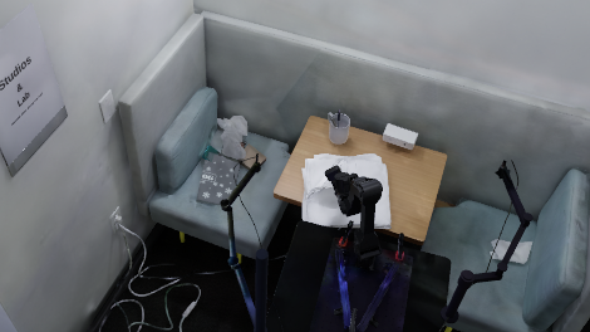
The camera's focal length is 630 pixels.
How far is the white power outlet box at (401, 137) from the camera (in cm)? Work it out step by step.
Actual size ≈ 14.2 cm
Edge pixels: (384, 131), (415, 142)
Size in pixels = √((415 - 384)² + (142 - 131)²) = 33 px
Depth = focal length · actual size / size in pixels = 630 · 14.2 / 33 = 271.1 cm
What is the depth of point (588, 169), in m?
2.671
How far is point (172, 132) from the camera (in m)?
2.848
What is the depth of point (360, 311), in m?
2.178
